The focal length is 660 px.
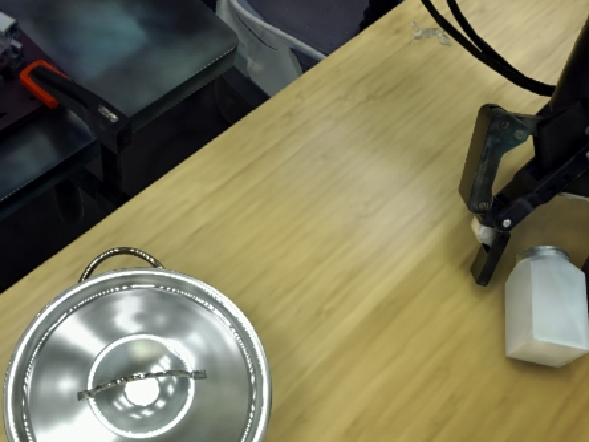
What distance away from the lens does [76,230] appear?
50.47 inches

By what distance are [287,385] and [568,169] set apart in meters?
0.197

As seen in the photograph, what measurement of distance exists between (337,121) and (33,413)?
283 mm

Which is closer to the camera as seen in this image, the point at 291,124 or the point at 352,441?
the point at 352,441

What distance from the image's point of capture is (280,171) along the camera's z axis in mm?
440

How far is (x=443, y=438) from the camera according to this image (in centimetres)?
37.3

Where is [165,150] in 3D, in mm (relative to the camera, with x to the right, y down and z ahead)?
(-277, -150, 1414)

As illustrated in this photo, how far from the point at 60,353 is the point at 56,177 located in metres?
0.261

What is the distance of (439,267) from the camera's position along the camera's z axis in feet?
1.404

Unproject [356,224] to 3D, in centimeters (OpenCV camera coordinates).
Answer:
(4.0, 0.3, 43.2)

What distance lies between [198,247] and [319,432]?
0.130m

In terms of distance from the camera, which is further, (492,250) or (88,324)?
(492,250)

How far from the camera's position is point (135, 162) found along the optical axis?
138.4 centimetres

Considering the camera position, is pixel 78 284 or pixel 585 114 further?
pixel 585 114

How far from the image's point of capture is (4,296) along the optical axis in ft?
1.190

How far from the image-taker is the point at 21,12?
579 mm

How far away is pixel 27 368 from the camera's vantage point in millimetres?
295
